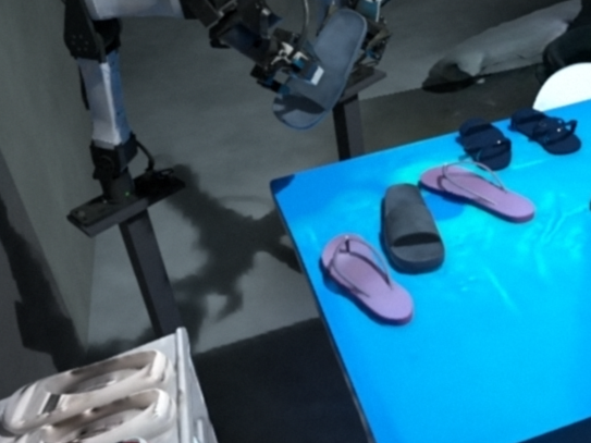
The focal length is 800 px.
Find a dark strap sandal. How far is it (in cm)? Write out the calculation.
Pixel: (536, 119)
Edge pixels: (510, 122), (581, 142)
Apparent size = √((581 - 510)² + (142 - 122)²) = 74 px
Real size ≈ 17.2 cm
Distance = focal length × real size / apparent size = 800 × 17.2 / 74 = 185.9 cm
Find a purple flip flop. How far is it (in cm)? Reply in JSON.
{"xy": [452, 177], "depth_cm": 162.7}
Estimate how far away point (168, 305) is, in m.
1.808
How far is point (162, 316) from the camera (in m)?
1.807
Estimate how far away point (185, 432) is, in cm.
119.1
